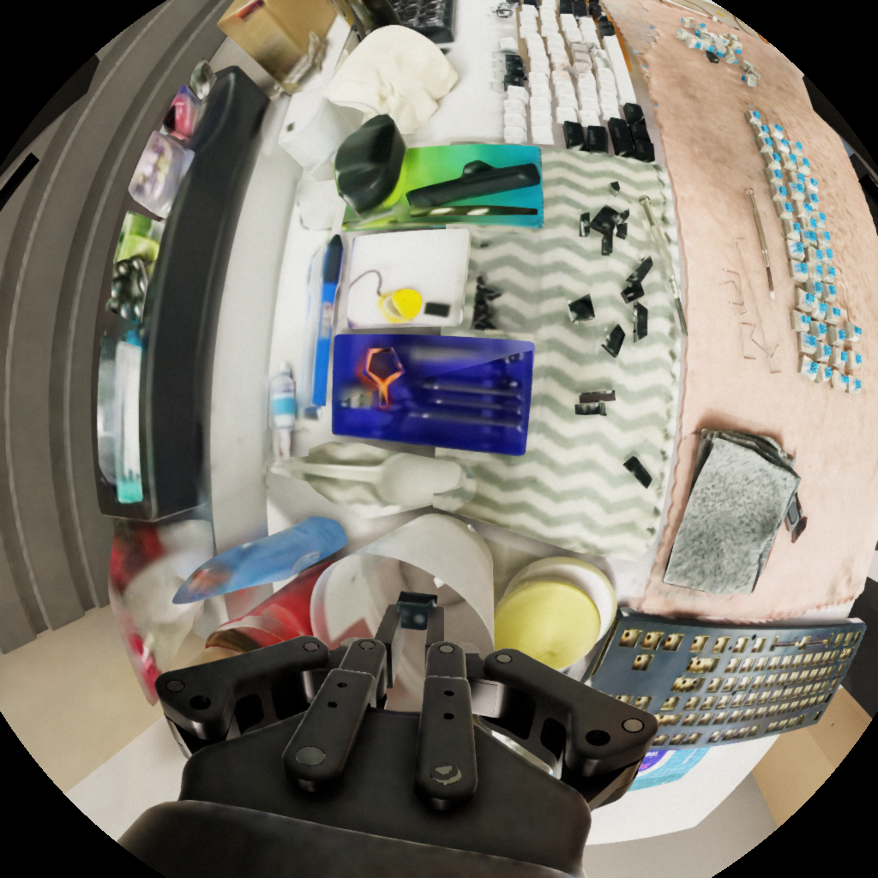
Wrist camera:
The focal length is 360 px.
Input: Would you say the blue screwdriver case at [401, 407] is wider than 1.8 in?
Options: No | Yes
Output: Yes
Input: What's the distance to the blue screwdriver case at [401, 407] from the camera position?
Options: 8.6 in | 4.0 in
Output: 8.6 in
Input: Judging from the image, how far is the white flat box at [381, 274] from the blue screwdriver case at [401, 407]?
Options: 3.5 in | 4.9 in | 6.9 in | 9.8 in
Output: 3.5 in
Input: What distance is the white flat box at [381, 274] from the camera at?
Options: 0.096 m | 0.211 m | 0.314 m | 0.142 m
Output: 0.211 m
